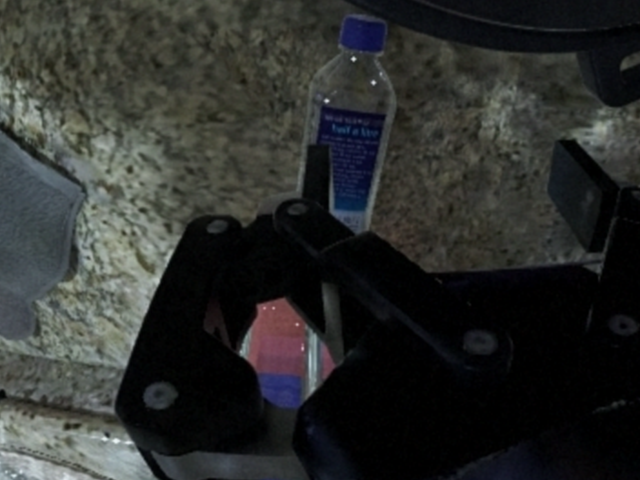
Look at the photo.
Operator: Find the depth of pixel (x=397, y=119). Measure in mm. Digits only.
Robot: 383
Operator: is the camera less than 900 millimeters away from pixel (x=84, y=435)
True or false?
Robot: true
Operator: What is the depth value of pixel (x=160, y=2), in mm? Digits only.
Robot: 330
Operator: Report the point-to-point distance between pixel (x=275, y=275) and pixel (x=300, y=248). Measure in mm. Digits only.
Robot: 18
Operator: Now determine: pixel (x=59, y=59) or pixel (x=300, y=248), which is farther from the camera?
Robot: pixel (x=59, y=59)
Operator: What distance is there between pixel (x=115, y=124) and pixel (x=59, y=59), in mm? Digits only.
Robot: 75
